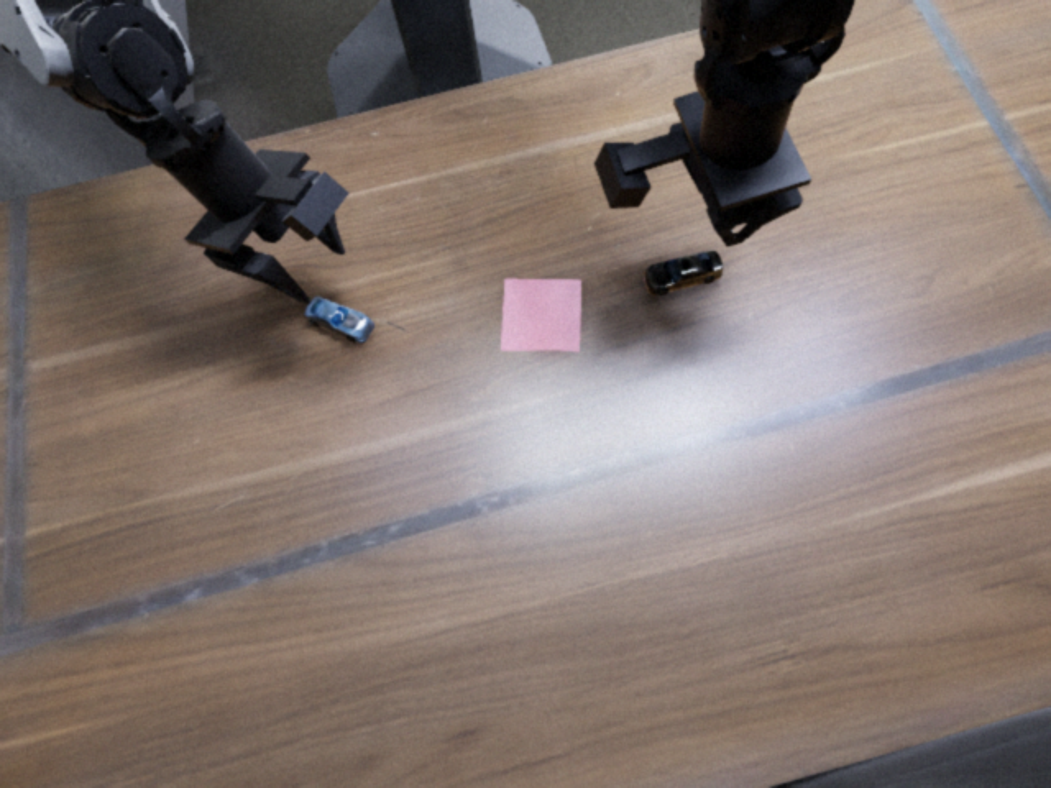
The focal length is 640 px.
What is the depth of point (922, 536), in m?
0.54
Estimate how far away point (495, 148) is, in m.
0.70
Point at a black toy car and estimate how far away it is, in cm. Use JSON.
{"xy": [697, 271], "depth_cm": 61.3}
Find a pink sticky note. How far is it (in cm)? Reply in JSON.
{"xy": [559, 309], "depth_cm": 63.1}
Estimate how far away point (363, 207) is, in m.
0.69
